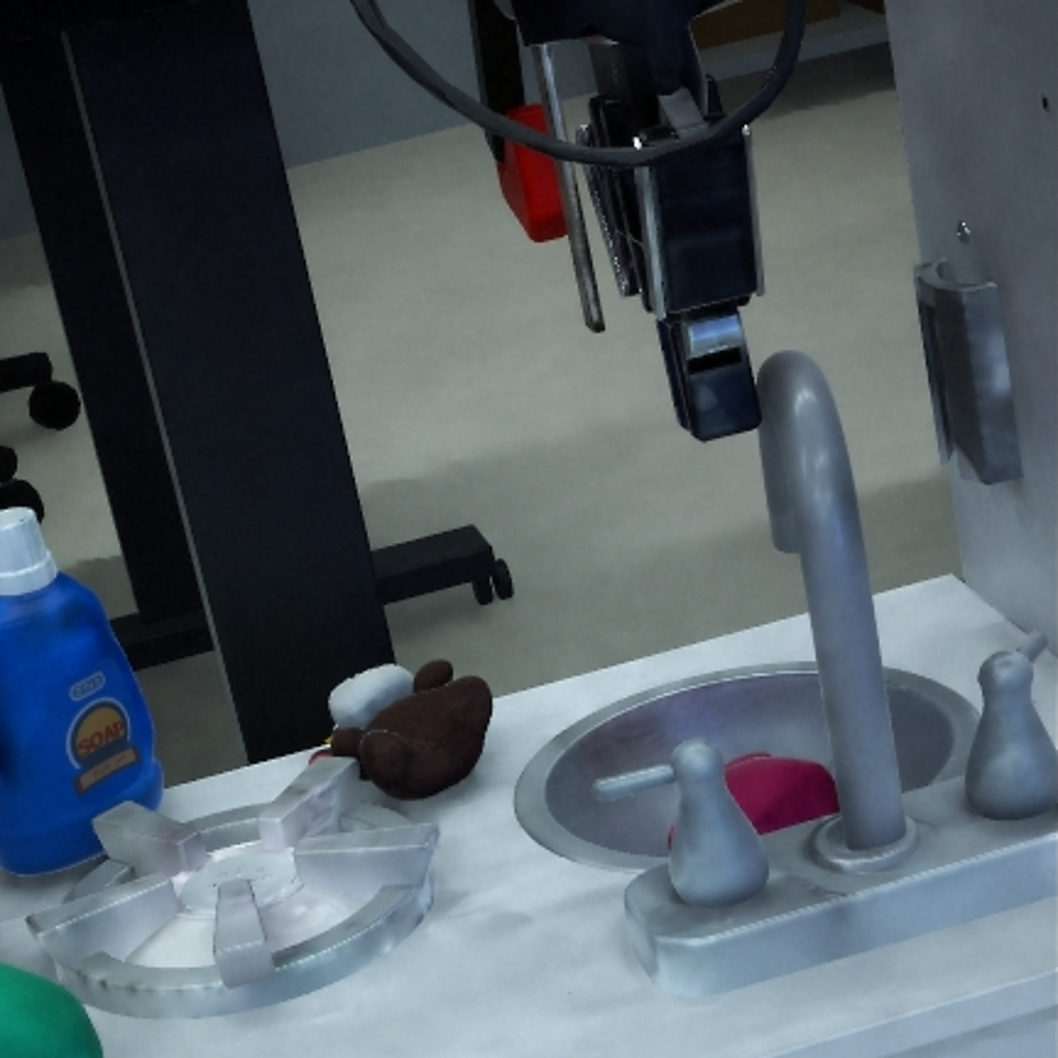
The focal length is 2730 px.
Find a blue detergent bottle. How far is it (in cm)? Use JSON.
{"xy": [64, 723], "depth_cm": 96.5}
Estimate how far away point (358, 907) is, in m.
0.899
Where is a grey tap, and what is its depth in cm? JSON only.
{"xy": [873, 802], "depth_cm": 82.6}
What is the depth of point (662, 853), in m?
1.009
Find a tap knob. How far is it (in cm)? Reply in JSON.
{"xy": [704, 829], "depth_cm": 81.8}
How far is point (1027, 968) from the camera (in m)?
0.792
